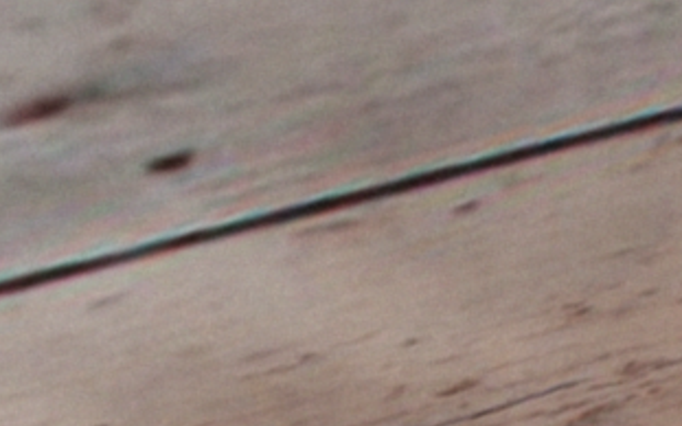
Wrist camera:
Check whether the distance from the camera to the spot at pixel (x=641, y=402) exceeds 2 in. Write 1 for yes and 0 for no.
1
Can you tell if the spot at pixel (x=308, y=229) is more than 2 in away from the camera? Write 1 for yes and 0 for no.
1
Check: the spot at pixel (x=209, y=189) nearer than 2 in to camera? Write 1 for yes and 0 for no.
0
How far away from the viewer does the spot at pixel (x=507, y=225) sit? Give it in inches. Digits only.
3.9
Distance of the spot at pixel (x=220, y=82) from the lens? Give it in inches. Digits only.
3.1
